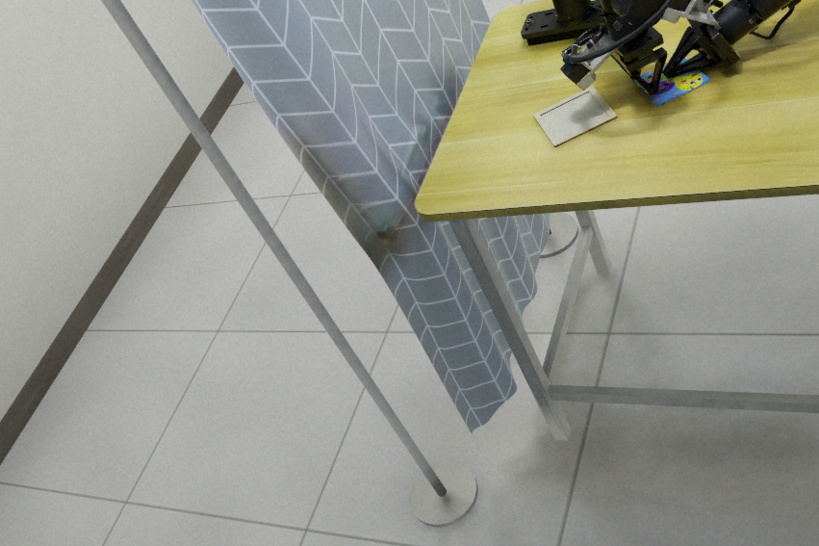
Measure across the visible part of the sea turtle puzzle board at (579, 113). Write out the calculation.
Actual span ≈ 10.9 cm
Edges: (543, 131), (605, 101)
Span in pixels = sqrt((605 - 543)^2 + (131 - 101)^2) = 69 px
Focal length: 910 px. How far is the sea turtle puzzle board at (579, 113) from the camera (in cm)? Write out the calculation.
Depth = focal length * actual span / span in pixels = 910 * 10.9 / 69 = 143.8 cm
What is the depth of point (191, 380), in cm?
270.1
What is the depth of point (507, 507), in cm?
194.9
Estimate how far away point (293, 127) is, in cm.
144.5
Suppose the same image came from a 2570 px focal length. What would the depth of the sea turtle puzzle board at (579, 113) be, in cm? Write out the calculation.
Depth = focal length * actual span / span in pixels = 2570 * 10.9 / 69 = 406.0 cm
